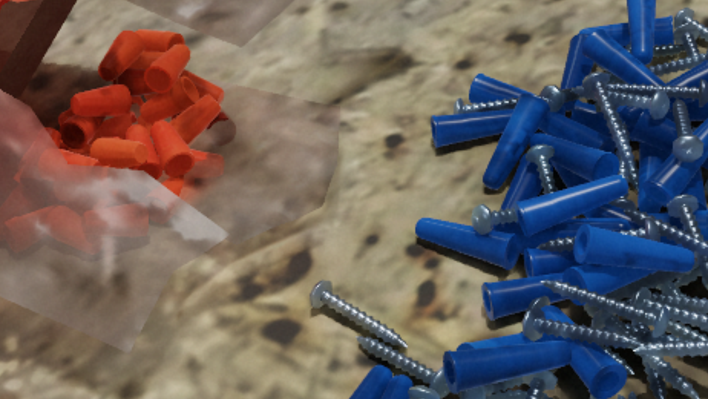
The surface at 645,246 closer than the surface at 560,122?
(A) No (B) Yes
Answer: (B)
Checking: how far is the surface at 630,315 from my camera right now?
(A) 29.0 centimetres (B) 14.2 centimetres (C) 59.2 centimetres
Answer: (A)
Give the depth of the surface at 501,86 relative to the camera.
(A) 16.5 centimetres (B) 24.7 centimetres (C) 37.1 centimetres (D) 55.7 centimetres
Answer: (C)
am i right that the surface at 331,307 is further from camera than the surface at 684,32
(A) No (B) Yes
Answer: (A)
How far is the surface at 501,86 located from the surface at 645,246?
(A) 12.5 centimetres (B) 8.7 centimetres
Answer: (B)
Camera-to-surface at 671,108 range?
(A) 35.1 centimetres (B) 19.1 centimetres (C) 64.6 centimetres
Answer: (A)
